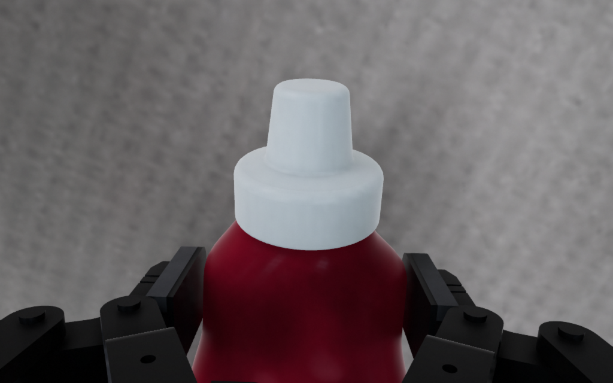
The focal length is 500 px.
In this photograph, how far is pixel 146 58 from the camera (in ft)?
0.604

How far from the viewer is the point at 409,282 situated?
144 mm

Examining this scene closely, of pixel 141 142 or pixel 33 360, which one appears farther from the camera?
pixel 141 142

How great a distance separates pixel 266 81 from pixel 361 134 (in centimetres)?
4.1

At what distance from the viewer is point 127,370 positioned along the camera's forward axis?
80 millimetres

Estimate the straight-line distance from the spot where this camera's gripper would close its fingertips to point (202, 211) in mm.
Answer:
65

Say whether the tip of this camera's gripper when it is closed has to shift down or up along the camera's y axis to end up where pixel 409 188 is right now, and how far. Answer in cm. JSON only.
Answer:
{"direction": "up", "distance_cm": 2.9}

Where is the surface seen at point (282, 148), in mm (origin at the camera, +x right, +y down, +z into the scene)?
(-6, -10, 121)

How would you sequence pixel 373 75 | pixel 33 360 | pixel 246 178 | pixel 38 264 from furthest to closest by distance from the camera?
pixel 38 264 → pixel 373 75 → pixel 246 178 → pixel 33 360

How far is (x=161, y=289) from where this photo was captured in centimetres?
12.2

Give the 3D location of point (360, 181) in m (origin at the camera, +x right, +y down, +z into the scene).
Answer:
(0.013, -0.003, 0.121)

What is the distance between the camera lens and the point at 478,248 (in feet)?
0.673

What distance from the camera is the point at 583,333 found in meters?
0.103

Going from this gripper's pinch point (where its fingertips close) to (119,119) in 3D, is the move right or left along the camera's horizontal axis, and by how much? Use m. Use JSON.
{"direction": "left", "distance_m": 0.070}

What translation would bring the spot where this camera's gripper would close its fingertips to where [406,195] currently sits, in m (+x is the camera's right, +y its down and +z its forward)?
(0.040, -0.026, 0.044)

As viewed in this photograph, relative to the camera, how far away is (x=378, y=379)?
140 millimetres

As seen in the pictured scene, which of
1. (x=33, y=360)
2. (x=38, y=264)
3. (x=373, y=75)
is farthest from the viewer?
(x=38, y=264)

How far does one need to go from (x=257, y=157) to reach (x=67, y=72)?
0.326ft

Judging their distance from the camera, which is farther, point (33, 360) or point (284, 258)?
point (284, 258)

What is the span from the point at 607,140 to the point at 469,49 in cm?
6.5

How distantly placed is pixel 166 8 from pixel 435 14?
96 mm

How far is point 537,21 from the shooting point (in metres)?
0.180

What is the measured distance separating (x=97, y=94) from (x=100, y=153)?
23 millimetres

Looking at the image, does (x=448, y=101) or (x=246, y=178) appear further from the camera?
(x=448, y=101)

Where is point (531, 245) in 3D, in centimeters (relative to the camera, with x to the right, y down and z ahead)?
(9.2, 2.2, 20.5)

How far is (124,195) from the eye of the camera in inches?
7.86

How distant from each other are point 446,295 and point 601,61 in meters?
0.119
